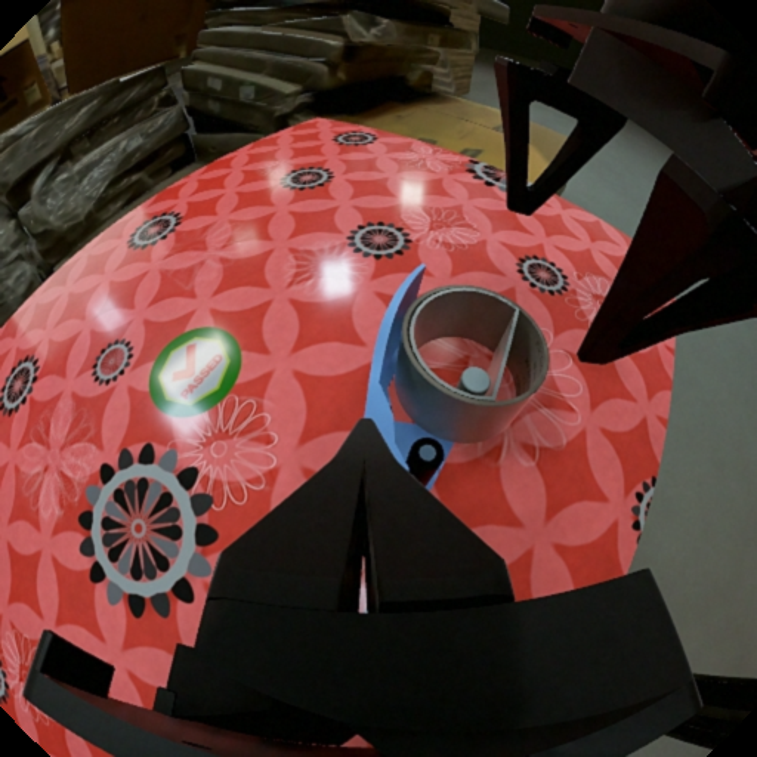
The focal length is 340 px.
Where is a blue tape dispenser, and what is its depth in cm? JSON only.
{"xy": [470, 312], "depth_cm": 20.8}
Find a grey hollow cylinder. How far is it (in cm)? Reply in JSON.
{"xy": [467, 428], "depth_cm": 17.4}
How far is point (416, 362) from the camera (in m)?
0.165
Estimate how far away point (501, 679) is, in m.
0.029
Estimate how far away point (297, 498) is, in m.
0.060
